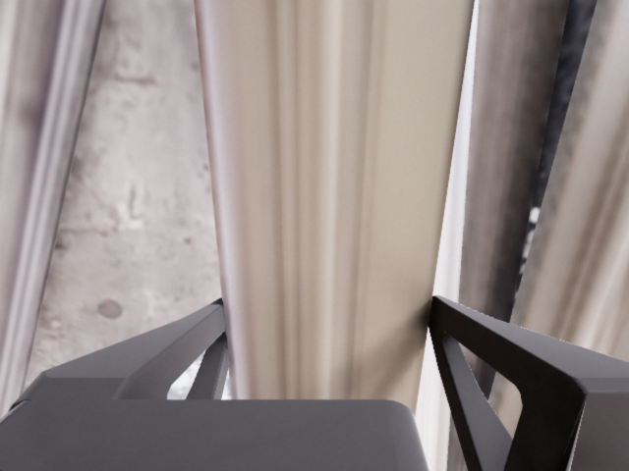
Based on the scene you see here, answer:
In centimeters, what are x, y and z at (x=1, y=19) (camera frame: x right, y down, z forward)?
(-12.3, -8.5, 15.3)

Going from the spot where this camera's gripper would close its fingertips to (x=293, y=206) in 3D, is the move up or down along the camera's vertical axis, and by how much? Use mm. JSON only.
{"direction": "up", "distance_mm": 37}

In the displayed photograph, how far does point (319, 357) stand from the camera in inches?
5.47

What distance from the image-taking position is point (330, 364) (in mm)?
144

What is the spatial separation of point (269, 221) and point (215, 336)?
1.58 inches

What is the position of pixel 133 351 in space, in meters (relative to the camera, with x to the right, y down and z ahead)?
(-0.039, 0.025, 0.085)

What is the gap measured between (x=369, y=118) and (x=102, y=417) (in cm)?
9.4

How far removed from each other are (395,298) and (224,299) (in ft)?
0.195

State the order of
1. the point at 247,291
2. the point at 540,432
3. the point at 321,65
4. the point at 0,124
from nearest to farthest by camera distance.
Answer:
the point at 540,432, the point at 321,65, the point at 247,291, the point at 0,124

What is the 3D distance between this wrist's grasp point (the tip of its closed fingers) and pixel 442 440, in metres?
0.177

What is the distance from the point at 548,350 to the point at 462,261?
5.81 inches

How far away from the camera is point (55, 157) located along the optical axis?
7.14 inches

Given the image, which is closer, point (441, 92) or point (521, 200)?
point (441, 92)

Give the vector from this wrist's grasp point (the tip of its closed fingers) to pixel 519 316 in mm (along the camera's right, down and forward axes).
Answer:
(108, 17, 70)

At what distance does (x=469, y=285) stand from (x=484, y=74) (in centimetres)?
11.7

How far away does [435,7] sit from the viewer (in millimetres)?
105

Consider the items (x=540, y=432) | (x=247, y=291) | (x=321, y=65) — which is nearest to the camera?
(x=540, y=432)

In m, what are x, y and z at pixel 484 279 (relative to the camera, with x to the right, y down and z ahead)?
(0.100, 0.026, 0.231)

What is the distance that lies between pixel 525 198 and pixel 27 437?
233 millimetres

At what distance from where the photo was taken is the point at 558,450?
0.075 meters

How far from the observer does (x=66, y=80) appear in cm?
16.9

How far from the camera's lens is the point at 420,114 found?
0.115m

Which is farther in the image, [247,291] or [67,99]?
[67,99]

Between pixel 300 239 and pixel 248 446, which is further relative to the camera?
pixel 300 239

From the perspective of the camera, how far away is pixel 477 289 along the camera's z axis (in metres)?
0.233

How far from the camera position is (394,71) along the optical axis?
0.355 ft

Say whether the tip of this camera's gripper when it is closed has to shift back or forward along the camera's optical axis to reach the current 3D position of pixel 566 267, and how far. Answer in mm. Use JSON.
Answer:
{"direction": "forward", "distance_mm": 51}
